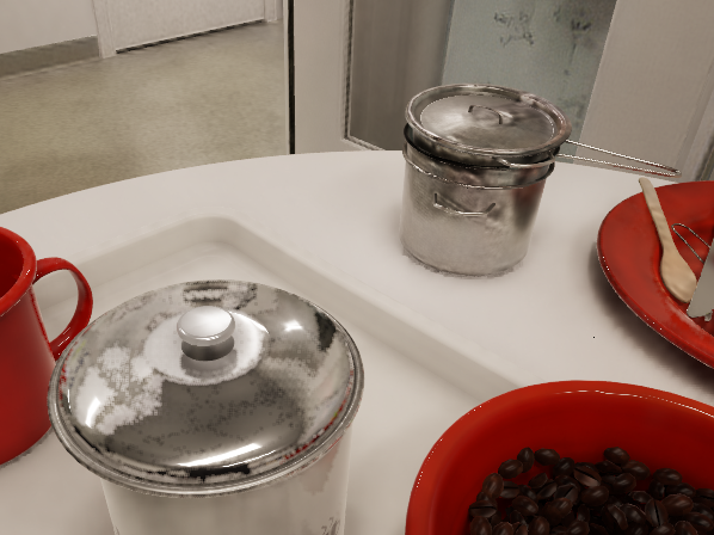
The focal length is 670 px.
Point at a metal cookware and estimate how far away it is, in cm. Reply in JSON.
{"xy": [546, 108], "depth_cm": 41.9}
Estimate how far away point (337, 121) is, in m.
1.597
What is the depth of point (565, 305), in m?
0.413
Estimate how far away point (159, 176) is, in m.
0.537
